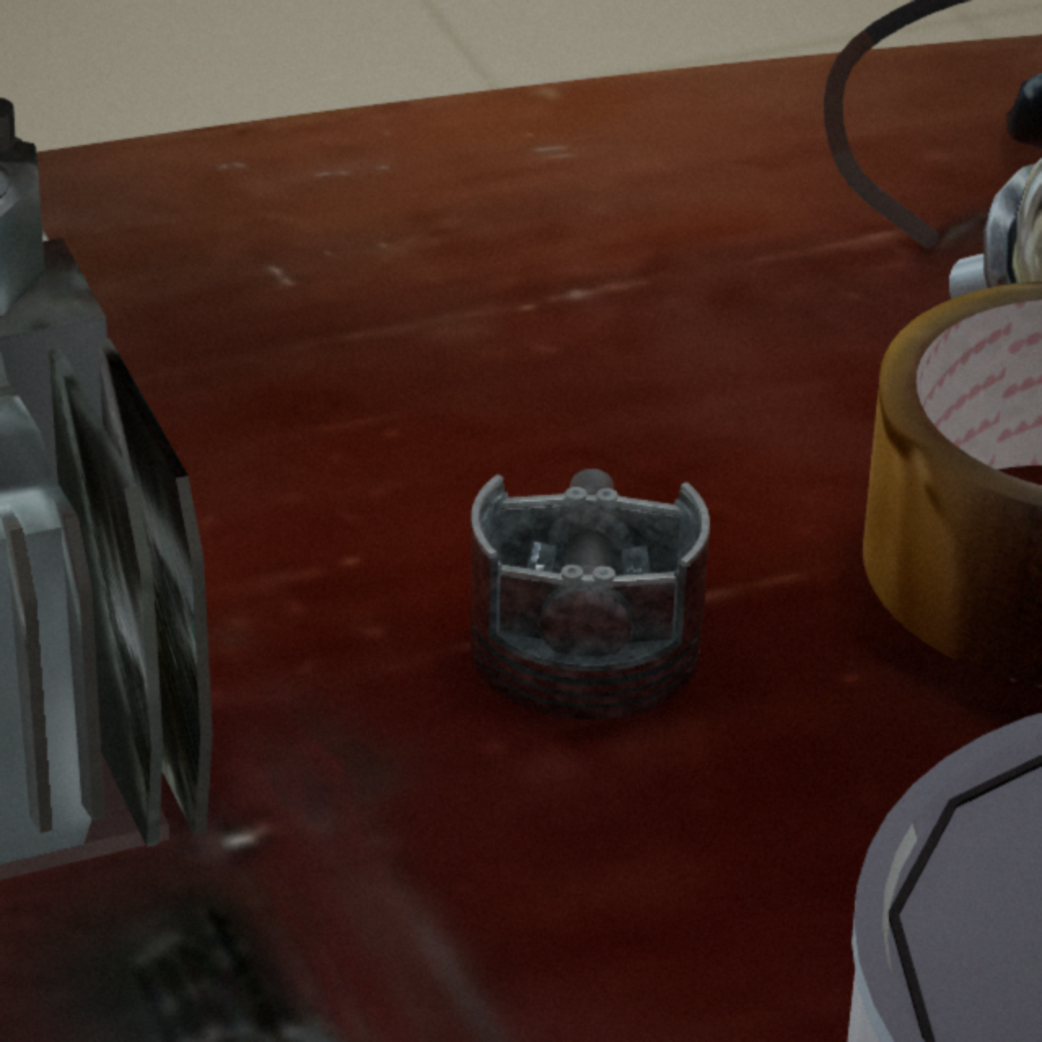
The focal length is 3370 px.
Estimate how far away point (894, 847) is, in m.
0.492
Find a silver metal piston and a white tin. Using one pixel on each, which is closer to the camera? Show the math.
Silver metal piston: pixel (635, 585), depth ≈ 69.7 cm
White tin: pixel (1023, 769), depth ≈ 51.1 cm
Compare the depths: 51.1 < 69.7
Closer: white tin
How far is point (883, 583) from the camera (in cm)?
74.0
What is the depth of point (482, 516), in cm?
71.1
